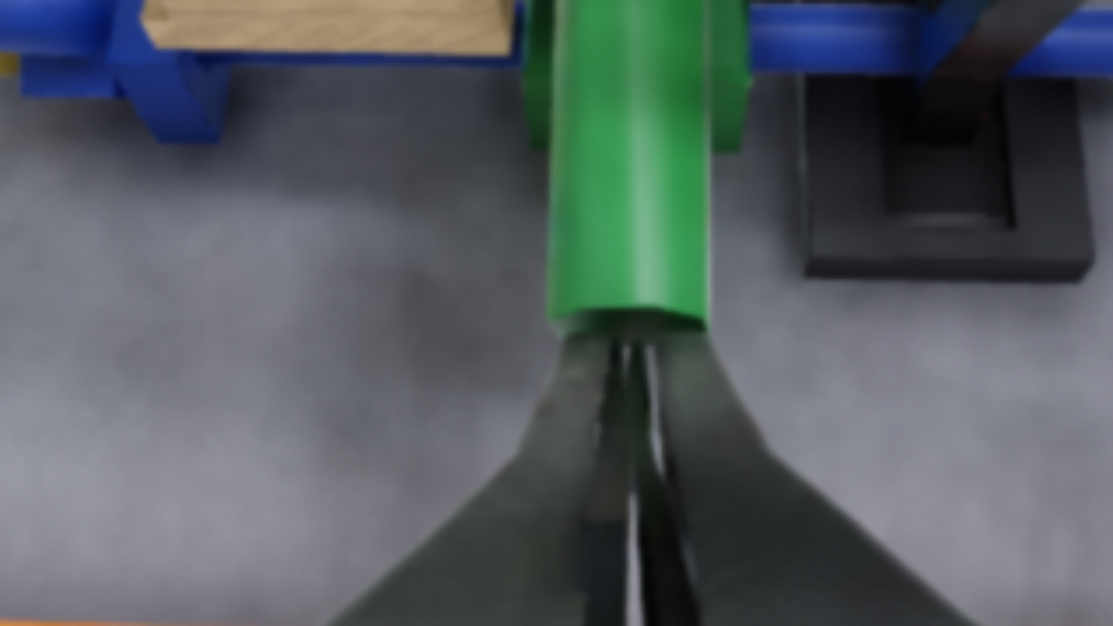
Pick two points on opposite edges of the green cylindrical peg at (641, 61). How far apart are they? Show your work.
Real size ≈ 1.4 cm
Edge pixels: (553, 61), (710, 61)
Size in pixels = 710 - 553 = 157 px
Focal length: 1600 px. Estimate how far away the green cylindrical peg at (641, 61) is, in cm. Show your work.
Depth = focal length · real size / size in pixels = 1600 · 1.4 / 157 = 14.3 cm
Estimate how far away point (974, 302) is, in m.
0.232
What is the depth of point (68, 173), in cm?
24.7
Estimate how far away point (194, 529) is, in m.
0.222
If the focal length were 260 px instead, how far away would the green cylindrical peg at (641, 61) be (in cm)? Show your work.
Depth = focal length · real size / size in pixels = 260 · 1.4 / 157 = 2.3 cm
